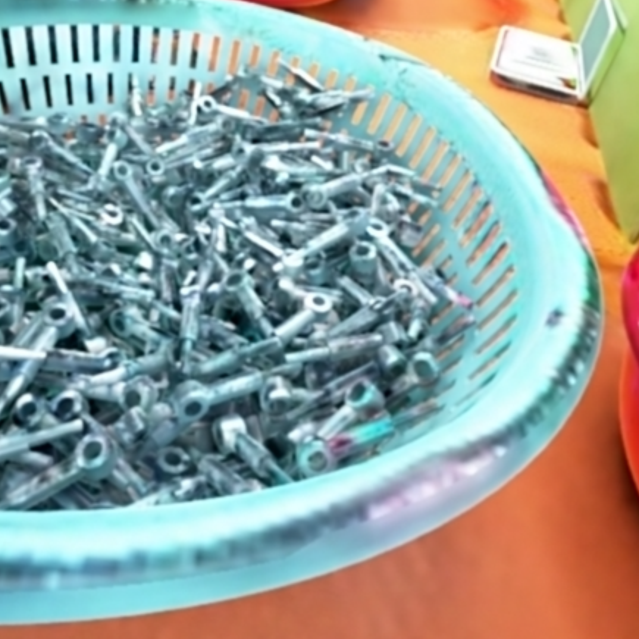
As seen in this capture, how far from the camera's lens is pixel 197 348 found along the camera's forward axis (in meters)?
0.212

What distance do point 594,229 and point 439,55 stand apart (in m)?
0.261

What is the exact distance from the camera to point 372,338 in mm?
201

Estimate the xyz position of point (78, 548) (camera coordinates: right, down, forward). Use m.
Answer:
(-0.035, 0.030, 0.089)

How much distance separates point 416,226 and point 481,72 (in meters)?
0.349

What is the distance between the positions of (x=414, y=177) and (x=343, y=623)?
0.541 feet

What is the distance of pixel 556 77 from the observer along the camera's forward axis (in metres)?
0.487

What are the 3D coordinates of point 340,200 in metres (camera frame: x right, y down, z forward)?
(0.009, -0.060, 0.261)

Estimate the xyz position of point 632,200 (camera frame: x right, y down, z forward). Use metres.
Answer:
(0.187, -0.080, 0.358)

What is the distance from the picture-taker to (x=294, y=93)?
0.290 m

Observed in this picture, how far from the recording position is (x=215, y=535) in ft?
0.312

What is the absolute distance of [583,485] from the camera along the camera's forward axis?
0.244 m

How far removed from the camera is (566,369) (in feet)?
0.434

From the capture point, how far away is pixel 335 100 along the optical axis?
27.4 centimetres

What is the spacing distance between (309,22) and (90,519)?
0.266 meters

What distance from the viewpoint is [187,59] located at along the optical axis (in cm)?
29.5
